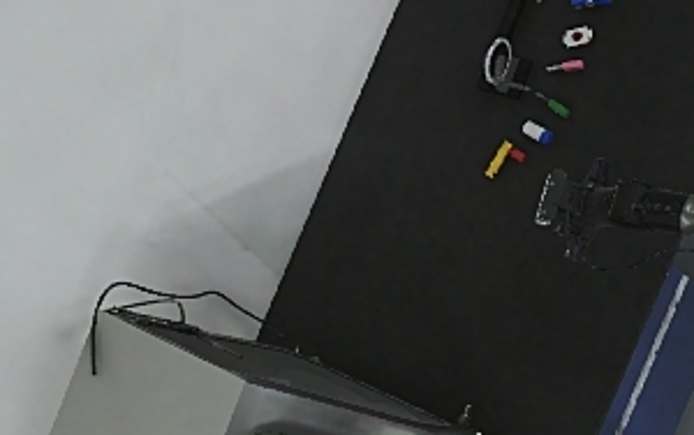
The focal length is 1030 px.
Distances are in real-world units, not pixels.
The spot at [274, 332] and the spot at [651, 322] are 0.77 m apart.
The distance between the lens and the spot at [327, 174] is 2.17 m.
The actual distance between the spot at [491, 126] and the spot at [327, 174] is close to 0.38 m.
From where the picture was taken, the spot at [651, 322] is about 1.89 m away.
The direct distance between the spot at [591, 345] and the spot at [586, 54] works out to 0.55 m.
In camera coordinates, the spot at [274, 332] has a depth of 2.15 m.
The spot at [591, 345] appears at a camera distance of 1.79 m.
In camera coordinates, the spot at [586, 54] has a depth of 1.93 m.
